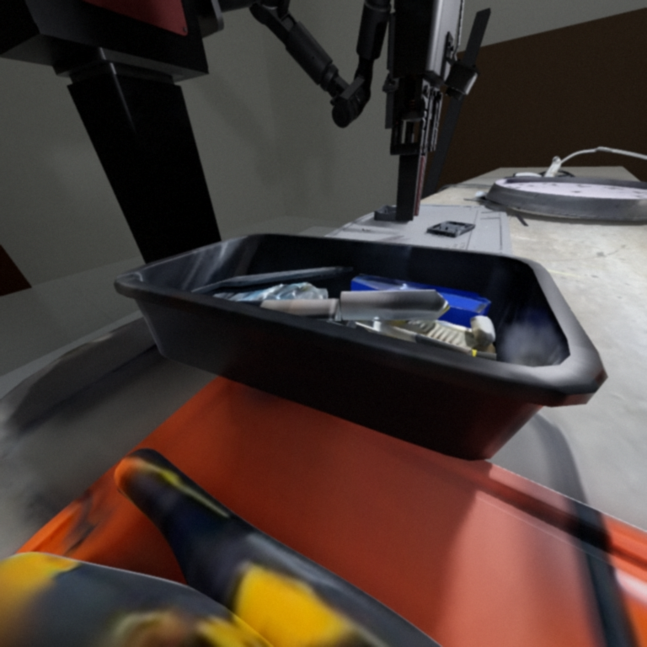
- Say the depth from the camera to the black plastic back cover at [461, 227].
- 14.1 in.
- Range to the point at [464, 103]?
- That's 57.4 in.
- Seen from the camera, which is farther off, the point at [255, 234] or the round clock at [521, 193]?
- I'd go with the round clock at [521, 193].
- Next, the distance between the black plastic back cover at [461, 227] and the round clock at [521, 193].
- ~5.5 in
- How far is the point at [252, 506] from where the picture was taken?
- Maybe 3.5 in.
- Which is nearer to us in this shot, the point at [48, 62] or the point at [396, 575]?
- I'd say the point at [396, 575].
